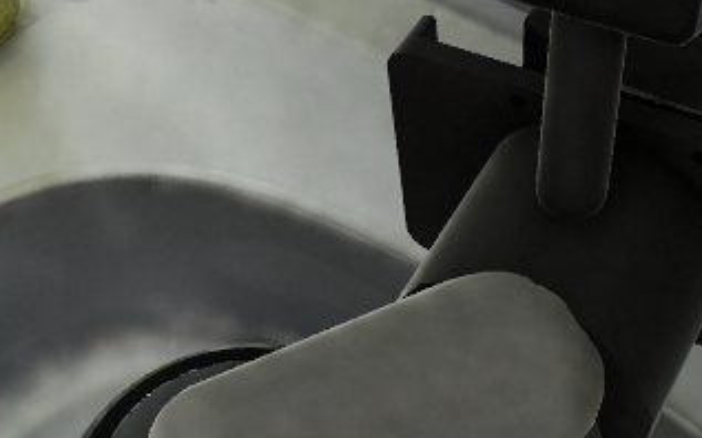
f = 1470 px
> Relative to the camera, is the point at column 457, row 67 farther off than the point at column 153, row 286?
No
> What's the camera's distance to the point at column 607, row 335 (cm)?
The point at column 607, row 335 sits about 26.9 cm away.
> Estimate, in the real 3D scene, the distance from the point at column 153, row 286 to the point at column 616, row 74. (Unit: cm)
They're about 37.4 cm apart.
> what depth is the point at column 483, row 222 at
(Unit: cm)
About 28.6 cm from the camera.
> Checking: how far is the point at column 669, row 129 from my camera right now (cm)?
28.6 cm.
